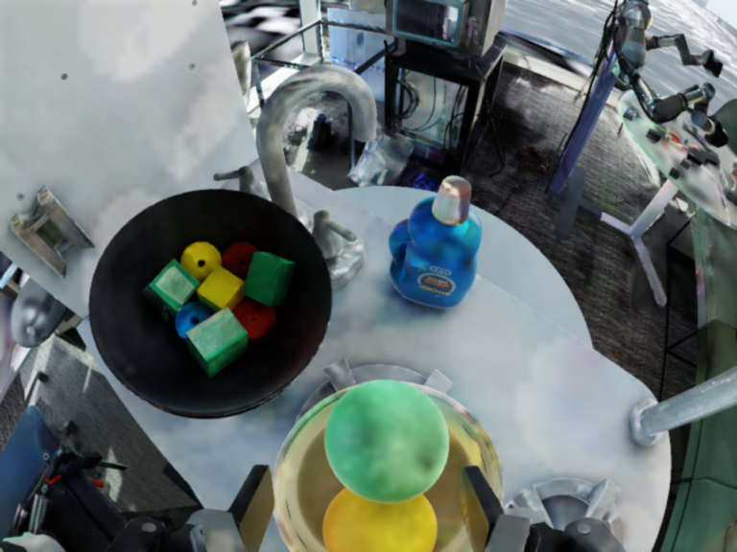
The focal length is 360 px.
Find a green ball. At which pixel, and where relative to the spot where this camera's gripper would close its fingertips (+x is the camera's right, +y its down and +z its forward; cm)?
[382, 425], offset (0.7, -1.9, 1.1)

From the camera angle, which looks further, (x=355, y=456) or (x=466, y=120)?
(x=466, y=120)

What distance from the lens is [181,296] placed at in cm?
24.9

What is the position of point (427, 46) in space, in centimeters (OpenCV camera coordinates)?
(26.4, -102.7, 139.3)

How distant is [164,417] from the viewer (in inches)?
10.27

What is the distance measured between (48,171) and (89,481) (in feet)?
2.103

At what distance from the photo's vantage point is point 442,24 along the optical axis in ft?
3.876

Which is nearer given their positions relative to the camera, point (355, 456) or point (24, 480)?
point (355, 456)

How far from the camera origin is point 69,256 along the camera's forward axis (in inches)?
10.28

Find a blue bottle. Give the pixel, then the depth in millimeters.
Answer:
[417,247], 249 millimeters

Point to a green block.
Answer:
(163,289)

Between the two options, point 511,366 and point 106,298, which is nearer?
point 106,298

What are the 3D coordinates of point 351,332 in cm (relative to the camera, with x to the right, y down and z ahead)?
(-1.4, 4.7, 30.3)

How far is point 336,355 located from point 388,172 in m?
1.779

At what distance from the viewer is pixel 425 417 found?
15.2 centimetres

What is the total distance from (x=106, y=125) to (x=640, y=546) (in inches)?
23.00

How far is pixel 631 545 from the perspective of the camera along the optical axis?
192 mm

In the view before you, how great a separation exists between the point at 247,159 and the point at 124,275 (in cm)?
22.3

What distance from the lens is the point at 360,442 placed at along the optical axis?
0.143 meters

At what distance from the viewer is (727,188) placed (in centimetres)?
106.9
